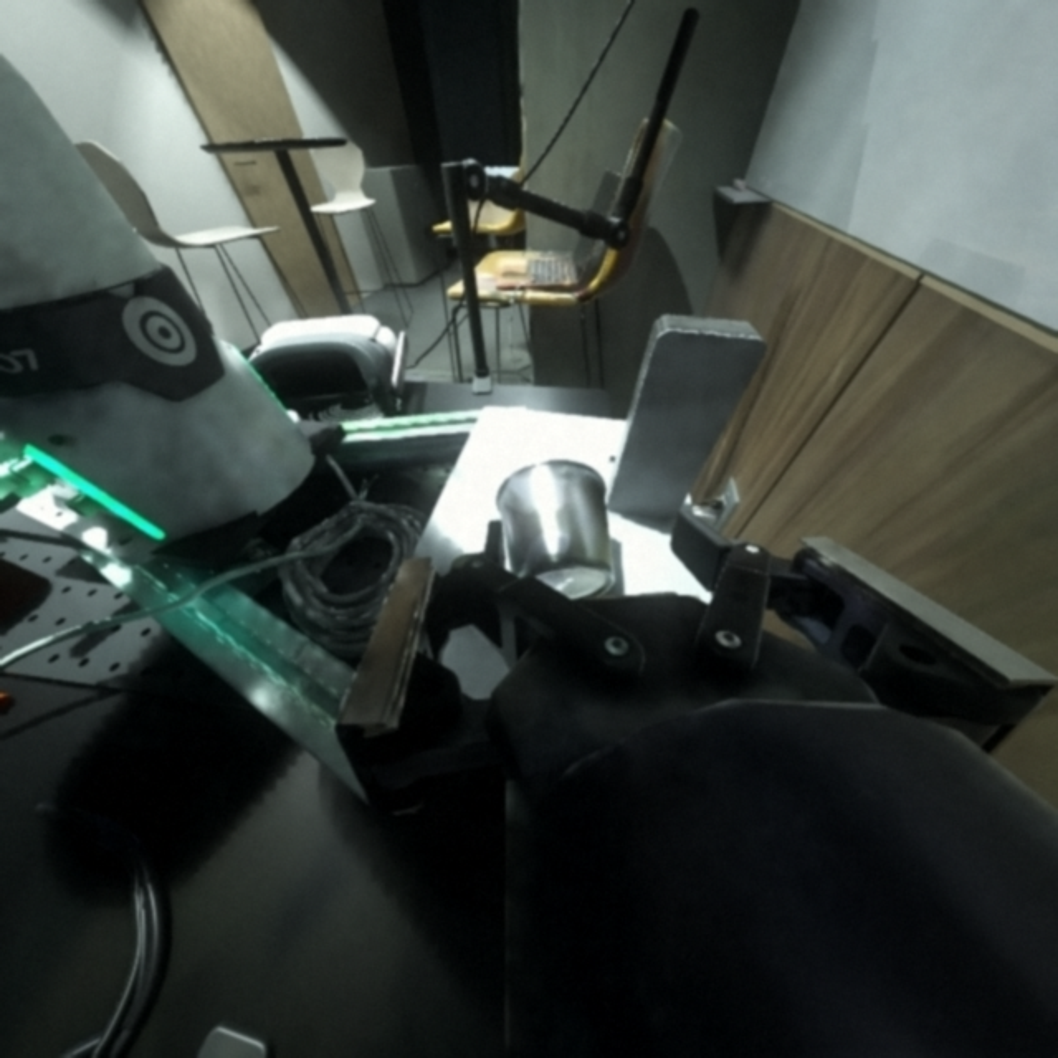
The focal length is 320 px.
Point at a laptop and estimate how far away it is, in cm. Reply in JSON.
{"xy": [571, 266], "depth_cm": 92.1}
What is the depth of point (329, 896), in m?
0.163
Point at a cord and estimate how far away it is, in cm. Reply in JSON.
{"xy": [124, 838], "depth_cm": 17.4}
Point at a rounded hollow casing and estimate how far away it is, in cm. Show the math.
Pixel: (354, 343)
Edges: (325, 319), (333, 406)
Apparent size = √((333 - 325)² + (406 - 319)²) = 87 px
Physical size ≈ 11.0 cm
Depth = focal length × physical size / apparent size = 320 × 11.0 / 87 = 40.5 cm
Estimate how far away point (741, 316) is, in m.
0.782
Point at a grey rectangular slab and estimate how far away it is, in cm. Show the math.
Pixel: (658, 432)
Edges: (658, 519), (715, 319)
Apparent size = √((715 - 658)² + (519 - 319)²) = 208 px
Physical size ≈ 12.8 cm
Depth = focal length × physical size / apparent size = 320 × 12.8 / 208 = 19.7 cm
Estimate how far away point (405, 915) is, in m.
0.158
